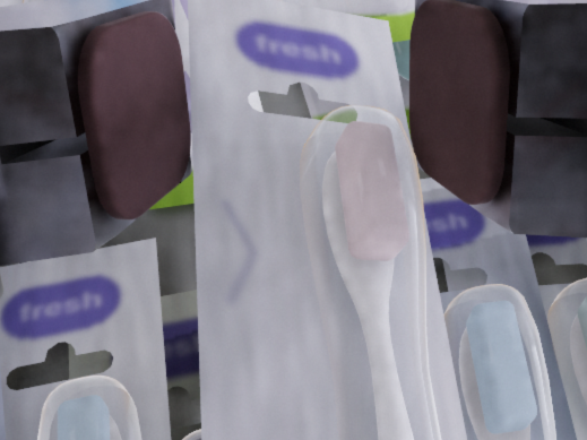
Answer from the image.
At what distance from the camera does the pink toothbrush packet @ (362, 439) appear (millimeters)? -> About 114 millimetres.
how far is it the spot at (281, 387) to the pink toothbrush packet @ (362, 439)
Measure in millimeters. -> Around 16 millimetres.
From the camera's viewpoint, is the spot at (61, 75) closer in than the spot at (181, 343)? Yes or no? -> Yes.
Tell me the distance from the viewpoint to the spot at (282, 48). Measure in millimeters. -> Approximately 160 millimetres.
Given the spot at (139, 236) and the spot at (177, 113), return the one farther from the camera. -> the spot at (139, 236)
